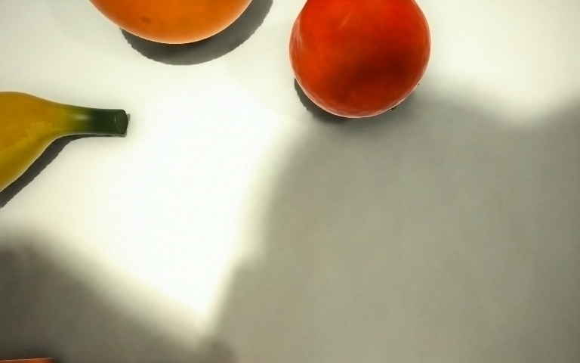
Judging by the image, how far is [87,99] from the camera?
192mm

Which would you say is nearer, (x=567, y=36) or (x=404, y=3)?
(x=404, y=3)

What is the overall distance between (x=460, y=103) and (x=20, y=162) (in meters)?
0.161

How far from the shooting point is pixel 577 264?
143mm

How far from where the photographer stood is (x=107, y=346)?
157 mm

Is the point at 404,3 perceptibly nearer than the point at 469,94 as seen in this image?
Yes

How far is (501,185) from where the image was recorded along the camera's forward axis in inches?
6.08

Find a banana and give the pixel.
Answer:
(24, 132)

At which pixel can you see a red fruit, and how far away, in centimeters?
(339, 57), 13.3 centimeters

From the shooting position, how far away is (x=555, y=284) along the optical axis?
142mm

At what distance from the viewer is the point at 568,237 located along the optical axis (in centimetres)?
14.6

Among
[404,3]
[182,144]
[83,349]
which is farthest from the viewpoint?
[182,144]

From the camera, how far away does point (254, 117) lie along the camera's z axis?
0.177 meters

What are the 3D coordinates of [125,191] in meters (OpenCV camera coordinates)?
(-0.062, 0.004, 0.175)

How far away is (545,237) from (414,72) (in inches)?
2.64

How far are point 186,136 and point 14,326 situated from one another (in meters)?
0.091

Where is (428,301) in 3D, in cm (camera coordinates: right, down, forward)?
(4.4, 3.8, 14.6)

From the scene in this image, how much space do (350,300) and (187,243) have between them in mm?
60

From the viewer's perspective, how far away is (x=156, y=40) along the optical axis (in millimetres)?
168
